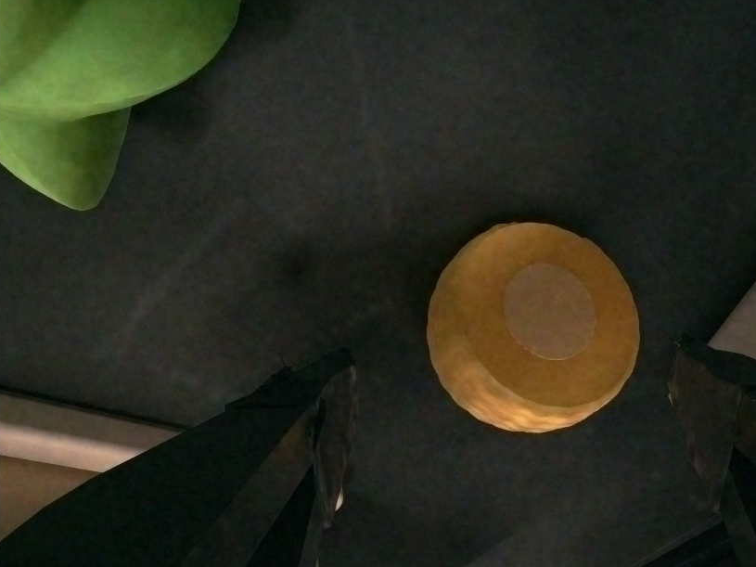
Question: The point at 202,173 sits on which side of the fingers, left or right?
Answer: Left.

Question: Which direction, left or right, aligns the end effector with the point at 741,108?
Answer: Right.

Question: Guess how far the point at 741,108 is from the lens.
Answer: 14.7 centimetres.

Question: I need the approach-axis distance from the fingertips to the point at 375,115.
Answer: 1.1 centimetres.

